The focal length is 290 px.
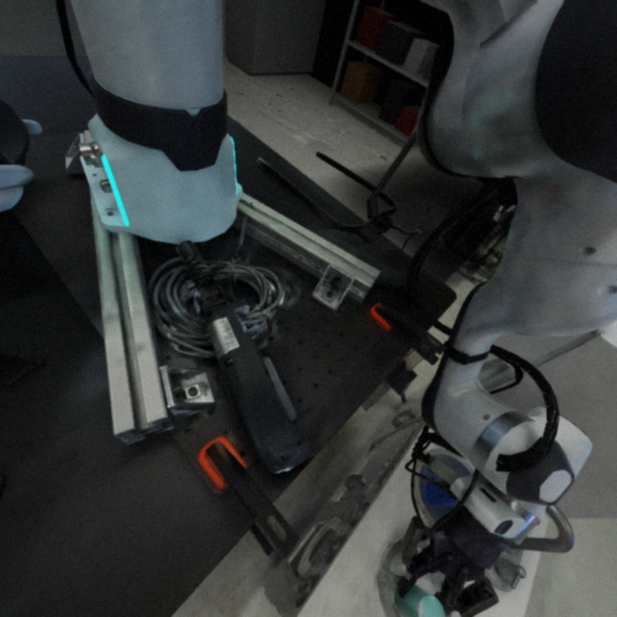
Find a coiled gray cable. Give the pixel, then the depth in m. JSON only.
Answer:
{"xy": [184, 338], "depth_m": 0.307}

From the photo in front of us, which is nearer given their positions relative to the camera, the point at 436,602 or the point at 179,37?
the point at 179,37

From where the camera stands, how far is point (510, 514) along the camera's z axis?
0.374 m

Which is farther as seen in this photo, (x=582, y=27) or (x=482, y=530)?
(x=482, y=530)

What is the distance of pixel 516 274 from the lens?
10.99 inches

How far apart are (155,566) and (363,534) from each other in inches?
16.87

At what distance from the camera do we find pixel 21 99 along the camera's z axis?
0.529m

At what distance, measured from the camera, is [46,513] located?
22.2 centimetres

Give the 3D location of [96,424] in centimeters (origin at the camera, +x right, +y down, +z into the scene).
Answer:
(-19.5, 10.7, 26.3)

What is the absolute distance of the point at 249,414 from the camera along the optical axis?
26.1 cm

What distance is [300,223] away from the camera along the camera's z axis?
0.506 metres

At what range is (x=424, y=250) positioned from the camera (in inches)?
14.60

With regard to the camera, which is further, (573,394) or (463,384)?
(573,394)

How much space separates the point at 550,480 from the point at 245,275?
0.436 meters

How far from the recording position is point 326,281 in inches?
15.82

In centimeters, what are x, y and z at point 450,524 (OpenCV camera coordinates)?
(21.2, 32.2, 42.6)

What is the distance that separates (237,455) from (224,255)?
261 mm

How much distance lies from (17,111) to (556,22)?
762 mm
